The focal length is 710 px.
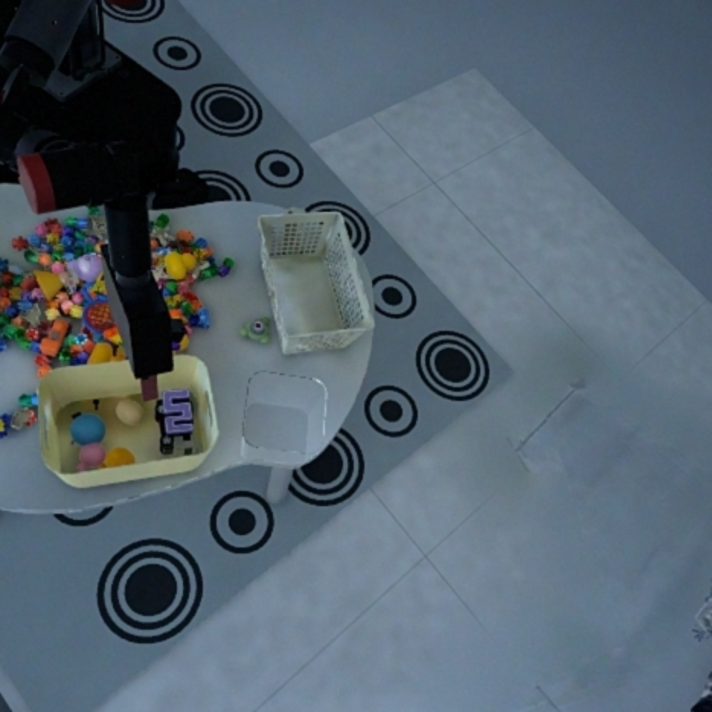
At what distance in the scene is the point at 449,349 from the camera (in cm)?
188.9

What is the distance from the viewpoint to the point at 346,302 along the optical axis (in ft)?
4.096

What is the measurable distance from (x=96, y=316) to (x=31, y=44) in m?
0.419

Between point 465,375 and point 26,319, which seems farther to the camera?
point 465,375

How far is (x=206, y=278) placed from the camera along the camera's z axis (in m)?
1.247

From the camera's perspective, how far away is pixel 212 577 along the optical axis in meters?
1.478

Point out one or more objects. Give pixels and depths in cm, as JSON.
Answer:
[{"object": "purple number toy", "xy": [174, 416], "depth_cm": 105.2}, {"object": "cream mesh basket", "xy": [308, 291], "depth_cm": 129.0}, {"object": "clear plastic box", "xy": [278, 403], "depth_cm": 116.3}, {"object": "yellow triangular toy", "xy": [49, 284], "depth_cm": 114.4}]

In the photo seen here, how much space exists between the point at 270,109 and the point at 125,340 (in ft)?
4.966

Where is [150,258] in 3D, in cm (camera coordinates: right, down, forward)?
(-22.1, -10.5, 76.1)

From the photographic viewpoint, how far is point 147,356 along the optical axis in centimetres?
77.7

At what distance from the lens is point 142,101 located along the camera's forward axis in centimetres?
161.8

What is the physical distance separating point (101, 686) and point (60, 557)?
0.865ft

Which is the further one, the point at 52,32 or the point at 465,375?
the point at 465,375

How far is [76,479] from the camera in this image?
38.44 inches

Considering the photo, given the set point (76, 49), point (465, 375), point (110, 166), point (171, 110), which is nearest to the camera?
point (110, 166)

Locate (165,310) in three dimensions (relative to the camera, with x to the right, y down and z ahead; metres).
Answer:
(-0.203, -0.049, 0.755)

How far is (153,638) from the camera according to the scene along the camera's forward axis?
55.04 inches

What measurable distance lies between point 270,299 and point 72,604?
72.8cm
